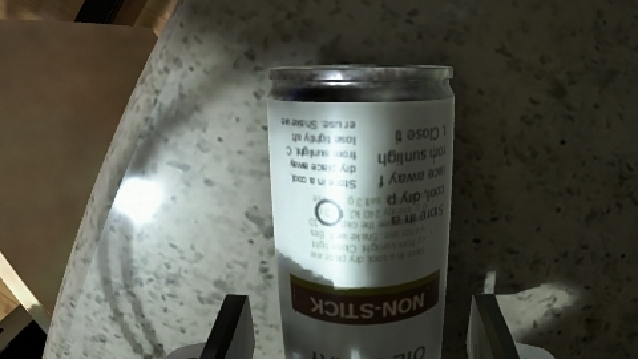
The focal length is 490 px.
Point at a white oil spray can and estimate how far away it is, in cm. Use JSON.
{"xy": [336, 134], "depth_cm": 11.4}
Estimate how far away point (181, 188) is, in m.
0.171
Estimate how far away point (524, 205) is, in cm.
17.3
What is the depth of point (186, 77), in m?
0.159
